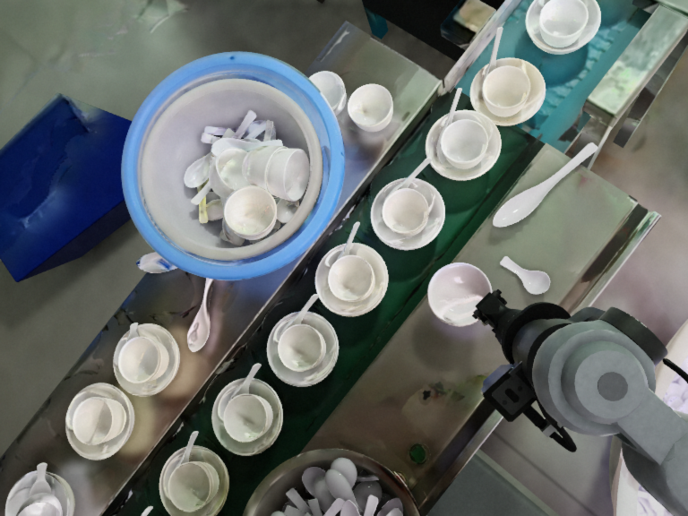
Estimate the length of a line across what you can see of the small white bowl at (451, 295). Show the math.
True size ≈ 8.8 cm
Opposite edges: (444, 322), (471, 265)
Size in pixels = √((471 − 444)² + (322 − 265)²) = 63 px
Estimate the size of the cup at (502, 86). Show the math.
True size ≈ 7.3 cm
Opposite edges: (489, 73), (522, 106)
Size in pixels = √((522 − 489)² + (106 − 73)²) = 47 px
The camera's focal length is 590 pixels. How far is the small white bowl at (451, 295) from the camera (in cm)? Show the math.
Distance = focal length × true size ÷ size in pixels = 590 × 8.8 ÷ 63 = 82.4 cm
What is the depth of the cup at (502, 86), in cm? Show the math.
Distance = focal length × true size ÷ size in pixels = 590 × 7.3 ÷ 47 = 91.6 cm
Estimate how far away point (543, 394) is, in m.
0.490
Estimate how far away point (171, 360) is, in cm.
94.9
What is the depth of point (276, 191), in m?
0.867
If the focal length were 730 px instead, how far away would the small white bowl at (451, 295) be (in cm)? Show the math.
Distance = focal length × true size ÷ size in pixels = 730 × 8.8 ÷ 63 = 102.0 cm
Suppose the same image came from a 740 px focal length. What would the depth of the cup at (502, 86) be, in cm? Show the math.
Distance = focal length × true size ÷ size in pixels = 740 × 7.3 ÷ 47 = 114.9 cm
